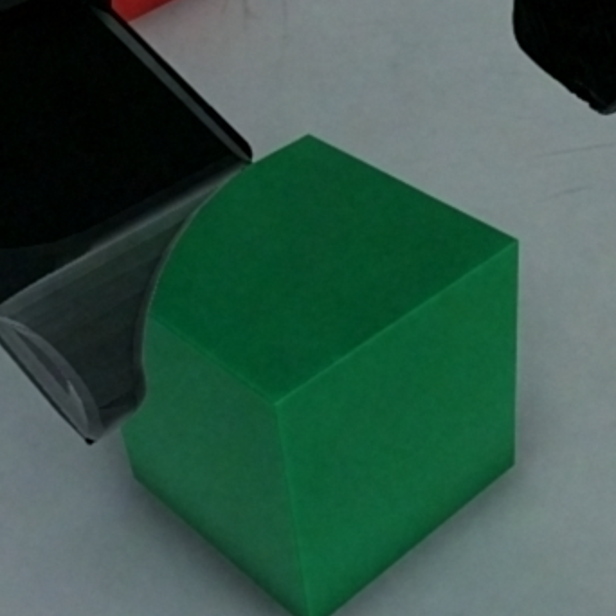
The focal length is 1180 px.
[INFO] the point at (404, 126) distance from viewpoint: 307 mm.
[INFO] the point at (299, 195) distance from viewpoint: 195 mm.
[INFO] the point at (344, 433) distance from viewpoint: 170 mm.
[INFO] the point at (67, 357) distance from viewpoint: 106 mm.
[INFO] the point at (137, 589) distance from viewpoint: 198 mm.
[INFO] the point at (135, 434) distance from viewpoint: 205 mm.
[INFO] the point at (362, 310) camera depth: 170 mm.
